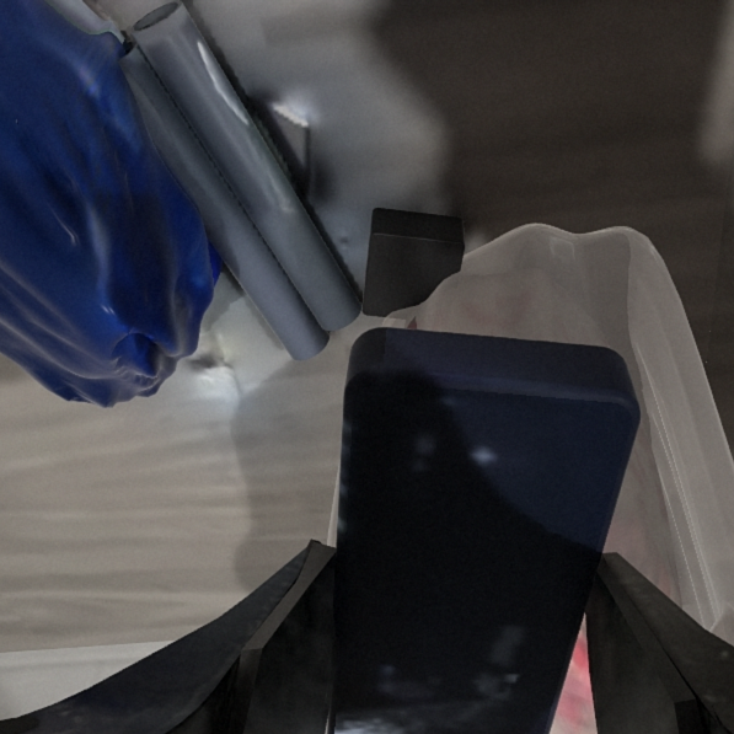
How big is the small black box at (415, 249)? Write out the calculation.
Actual size ≈ 4.6 cm
Opposite edges: (409, 307), (420, 212)
Apparent size = √((420 − 409)² + (307 − 212)²) = 96 px
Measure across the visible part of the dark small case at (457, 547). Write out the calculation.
Actual size ≈ 4.0 cm
Opposite edges: (337, 539), (601, 557)
Apparent size = √((601 − 337)² + (557 − 539)²) = 265 px
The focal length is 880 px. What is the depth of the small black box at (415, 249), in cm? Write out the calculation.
Distance = focal length × actual size / apparent size = 880 × 4.6 / 96 = 42.2 cm
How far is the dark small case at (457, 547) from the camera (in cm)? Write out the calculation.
Distance = focal length × actual size / apparent size = 880 × 4.0 / 265 = 13.3 cm
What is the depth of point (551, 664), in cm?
14.7
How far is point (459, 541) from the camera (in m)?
0.131
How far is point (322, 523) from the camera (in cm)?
59.4
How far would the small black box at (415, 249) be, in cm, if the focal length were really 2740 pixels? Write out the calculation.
Distance = focal length × actual size / apparent size = 2740 × 4.6 / 96 = 131.3 cm
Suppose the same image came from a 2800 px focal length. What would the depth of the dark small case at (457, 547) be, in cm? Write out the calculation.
Distance = focal length × actual size / apparent size = 2800 × 4.0 / 265 = 42.3 cm
